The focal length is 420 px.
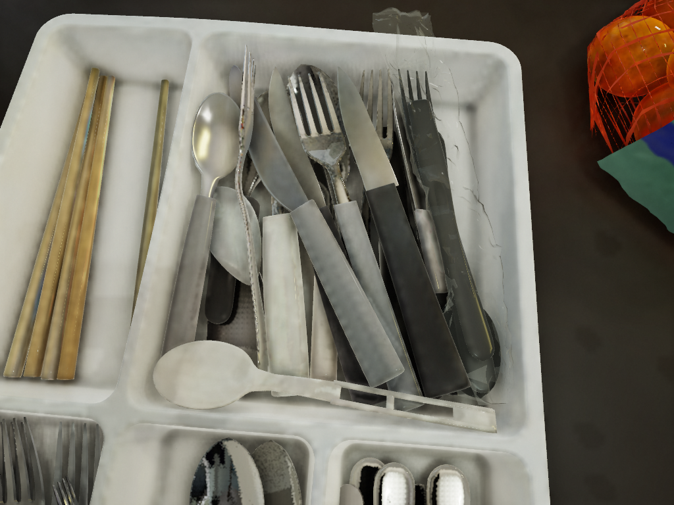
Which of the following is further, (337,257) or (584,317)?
(584,317)

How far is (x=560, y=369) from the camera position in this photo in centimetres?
23.9

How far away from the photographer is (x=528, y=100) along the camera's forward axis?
0.296 m

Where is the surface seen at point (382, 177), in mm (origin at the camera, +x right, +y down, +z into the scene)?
(26, -42, 240)

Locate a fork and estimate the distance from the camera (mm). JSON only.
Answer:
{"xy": [83, 477], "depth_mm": 209}

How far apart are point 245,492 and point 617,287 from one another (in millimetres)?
239

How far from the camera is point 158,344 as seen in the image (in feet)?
0.702

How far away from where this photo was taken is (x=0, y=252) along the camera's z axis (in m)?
0.228

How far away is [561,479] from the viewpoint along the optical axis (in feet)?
0.726

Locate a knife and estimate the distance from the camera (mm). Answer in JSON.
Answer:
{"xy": [433, 339], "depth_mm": 208}

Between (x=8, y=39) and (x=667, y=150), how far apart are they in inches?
17.22

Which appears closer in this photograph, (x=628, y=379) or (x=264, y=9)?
(x=628, y=379)

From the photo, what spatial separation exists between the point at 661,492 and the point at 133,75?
0.398 m

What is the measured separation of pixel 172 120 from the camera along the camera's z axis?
28.4 cm

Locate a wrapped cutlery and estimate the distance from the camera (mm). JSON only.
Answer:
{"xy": [432, 108], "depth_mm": 243}

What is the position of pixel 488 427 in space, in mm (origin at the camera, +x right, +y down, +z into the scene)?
(70, 81, 195)

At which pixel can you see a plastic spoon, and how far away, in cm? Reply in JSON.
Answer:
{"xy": [207, 374], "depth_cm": 21.0}

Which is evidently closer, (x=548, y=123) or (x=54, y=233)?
(x=54, y=233)

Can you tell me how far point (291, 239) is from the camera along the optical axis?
0.234 m

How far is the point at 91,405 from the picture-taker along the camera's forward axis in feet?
0.620

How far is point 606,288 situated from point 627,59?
0.464 ft
